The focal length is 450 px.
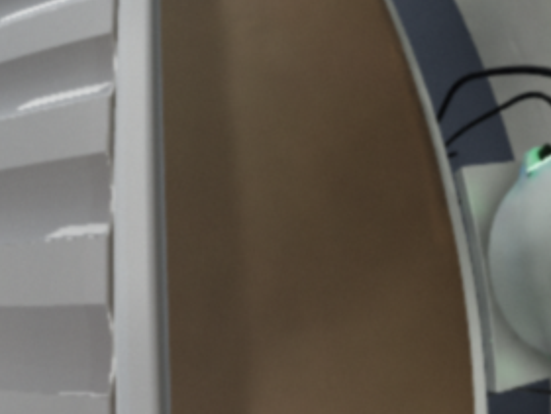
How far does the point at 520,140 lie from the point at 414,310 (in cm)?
101.7

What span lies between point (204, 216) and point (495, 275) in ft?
0.741

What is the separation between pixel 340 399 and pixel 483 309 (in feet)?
0.644

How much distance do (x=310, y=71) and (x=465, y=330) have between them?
162mm

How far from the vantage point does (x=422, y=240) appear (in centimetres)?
22.6

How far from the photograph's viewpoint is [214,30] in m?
0.258

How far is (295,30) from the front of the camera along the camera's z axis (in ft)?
0.851

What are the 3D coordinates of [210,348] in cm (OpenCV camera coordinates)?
(-2.9, 6.7, 20.6)

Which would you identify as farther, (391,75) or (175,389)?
(391,75)

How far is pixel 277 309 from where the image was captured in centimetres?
21.3

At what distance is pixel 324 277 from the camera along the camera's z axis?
0.716 ft

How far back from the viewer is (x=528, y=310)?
287 millimetres

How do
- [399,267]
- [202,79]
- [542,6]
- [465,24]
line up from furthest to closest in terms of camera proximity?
[465,24], [542,6], [202,79], [399,267]

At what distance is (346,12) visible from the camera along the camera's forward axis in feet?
0.870

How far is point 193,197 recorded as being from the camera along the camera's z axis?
0.744 feet

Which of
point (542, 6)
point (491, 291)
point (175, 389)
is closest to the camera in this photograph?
point (175, 389)

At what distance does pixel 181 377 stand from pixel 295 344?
0.056 meters

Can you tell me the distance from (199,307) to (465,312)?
0.446ft

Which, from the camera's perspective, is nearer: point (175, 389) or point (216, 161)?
point (175, 389)

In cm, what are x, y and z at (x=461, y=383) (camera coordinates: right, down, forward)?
(9.8, 8.6, 20.6)

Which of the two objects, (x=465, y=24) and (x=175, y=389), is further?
(x=465, y=24)

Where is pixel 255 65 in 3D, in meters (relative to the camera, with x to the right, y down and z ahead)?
(-0.009, -0.081, 0.251)

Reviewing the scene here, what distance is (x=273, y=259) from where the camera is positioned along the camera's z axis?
0.720 feet
